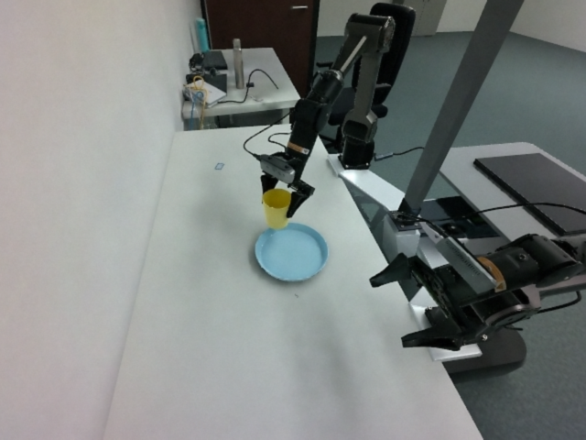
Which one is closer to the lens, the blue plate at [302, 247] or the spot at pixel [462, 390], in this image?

the blue plate at [302, 247]

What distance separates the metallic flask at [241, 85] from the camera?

1469 mm

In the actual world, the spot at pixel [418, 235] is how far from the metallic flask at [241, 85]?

1225 mm

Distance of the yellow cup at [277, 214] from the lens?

638 mm

